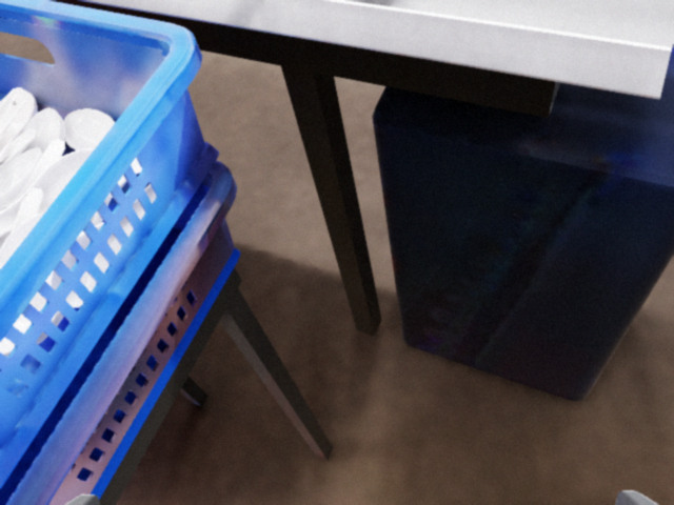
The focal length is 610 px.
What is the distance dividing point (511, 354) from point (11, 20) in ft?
2.863

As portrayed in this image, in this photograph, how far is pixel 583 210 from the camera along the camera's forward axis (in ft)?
2.185

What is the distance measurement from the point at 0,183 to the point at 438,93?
0.405 meters

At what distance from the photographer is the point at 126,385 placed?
1.538 ft

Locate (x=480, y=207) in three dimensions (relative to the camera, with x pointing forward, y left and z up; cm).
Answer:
(73.8, -17.4, 5.4)

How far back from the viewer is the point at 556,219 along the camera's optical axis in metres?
0.697

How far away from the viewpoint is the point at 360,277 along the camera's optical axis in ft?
3.407

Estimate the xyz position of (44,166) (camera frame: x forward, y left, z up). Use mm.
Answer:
(478, 230, 68)

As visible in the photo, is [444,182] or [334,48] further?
[444,182]

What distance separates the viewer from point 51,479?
1.260 feet

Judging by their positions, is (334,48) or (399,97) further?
(399,97)

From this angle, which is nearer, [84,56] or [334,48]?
[84,56]

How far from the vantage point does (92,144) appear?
0.515 metres

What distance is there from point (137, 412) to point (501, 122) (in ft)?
1.532

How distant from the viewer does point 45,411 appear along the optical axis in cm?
40.2

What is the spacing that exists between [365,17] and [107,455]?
377 millimetres

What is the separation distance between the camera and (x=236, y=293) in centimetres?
61.2
